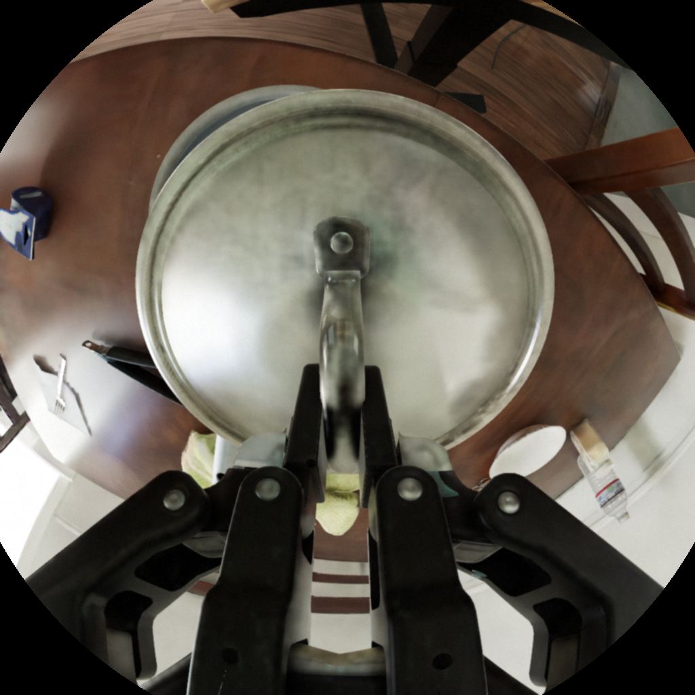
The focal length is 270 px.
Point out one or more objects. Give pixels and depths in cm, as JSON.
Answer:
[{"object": "spice jar", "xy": [598, 450], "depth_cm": 29.3}, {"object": "flat white rectangle", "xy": [72, 404], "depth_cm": 31.8}, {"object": "white bowl", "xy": [529, 456], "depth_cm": 36.6}]

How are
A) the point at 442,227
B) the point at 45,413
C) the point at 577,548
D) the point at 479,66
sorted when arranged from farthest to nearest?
the point at 479,66 → the point at 45,413 → the point at 442,227 → the point at 577,548

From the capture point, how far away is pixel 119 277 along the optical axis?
21.2 centimetres

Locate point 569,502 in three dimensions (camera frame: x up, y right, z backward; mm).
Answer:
(-431, 618, -497)

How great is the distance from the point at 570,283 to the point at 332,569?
149.9 cm

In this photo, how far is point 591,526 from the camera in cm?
38.8

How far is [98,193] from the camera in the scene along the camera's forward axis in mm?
161

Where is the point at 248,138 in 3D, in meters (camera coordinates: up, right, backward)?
(0.068, -0.032, -0.067)

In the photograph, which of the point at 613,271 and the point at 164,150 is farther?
the point at 613,271

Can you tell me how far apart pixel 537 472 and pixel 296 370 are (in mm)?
577

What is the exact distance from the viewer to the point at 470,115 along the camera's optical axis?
5.78 inches

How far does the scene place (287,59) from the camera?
12.2 cm

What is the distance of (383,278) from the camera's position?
91 millimetres

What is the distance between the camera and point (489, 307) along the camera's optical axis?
0.099 m

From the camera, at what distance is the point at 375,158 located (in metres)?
0.072

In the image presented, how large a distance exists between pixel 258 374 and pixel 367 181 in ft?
0.287

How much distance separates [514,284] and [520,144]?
17.7 centimetres

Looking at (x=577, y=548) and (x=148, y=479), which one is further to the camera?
(x=148, y=479)
